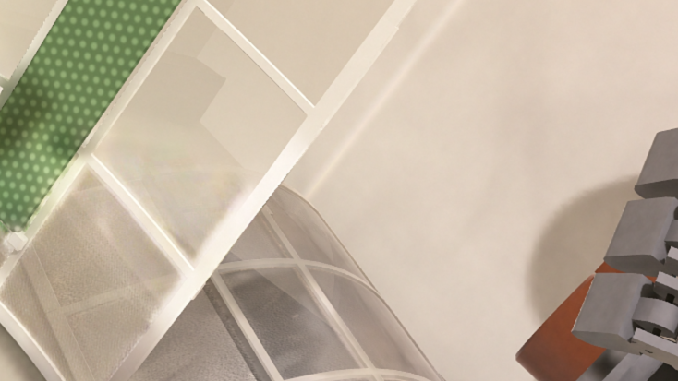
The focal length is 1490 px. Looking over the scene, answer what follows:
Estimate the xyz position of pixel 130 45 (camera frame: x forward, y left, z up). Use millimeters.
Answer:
(714, 100, 70)

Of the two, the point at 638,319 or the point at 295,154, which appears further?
the point at 295,154

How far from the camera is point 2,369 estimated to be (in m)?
0.733

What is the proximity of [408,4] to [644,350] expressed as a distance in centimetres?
19.6

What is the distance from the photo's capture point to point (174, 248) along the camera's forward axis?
2.322 ft

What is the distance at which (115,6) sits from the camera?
0.714 metres

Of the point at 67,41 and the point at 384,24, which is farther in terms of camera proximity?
the point at 67,41

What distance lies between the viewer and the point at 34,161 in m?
0.742

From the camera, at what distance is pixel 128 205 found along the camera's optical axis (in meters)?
0.724

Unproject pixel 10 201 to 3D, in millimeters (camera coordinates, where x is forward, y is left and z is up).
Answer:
(749, 165, -6)

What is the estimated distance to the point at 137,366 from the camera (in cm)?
71.4

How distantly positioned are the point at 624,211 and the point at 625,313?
4.9 cm

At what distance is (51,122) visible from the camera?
2.414 feet

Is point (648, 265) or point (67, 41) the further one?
point (67, 41)

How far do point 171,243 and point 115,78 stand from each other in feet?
0.277

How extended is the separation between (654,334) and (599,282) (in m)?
0.034

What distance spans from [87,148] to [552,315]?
0.274 m

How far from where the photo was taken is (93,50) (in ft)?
2.368

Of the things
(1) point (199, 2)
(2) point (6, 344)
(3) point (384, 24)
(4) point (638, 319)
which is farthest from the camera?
(2) point (6, 344)

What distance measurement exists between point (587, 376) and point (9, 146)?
1.099 feet

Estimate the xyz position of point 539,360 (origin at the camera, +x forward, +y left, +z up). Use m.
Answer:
(0.833, -0.112, -0.095)

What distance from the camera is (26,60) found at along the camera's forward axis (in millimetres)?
738

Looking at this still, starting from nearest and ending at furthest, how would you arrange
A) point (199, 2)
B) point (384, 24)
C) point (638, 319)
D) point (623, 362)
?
point (638, 319)
point (384, 24)
point (199, 2)
point (623, 362)
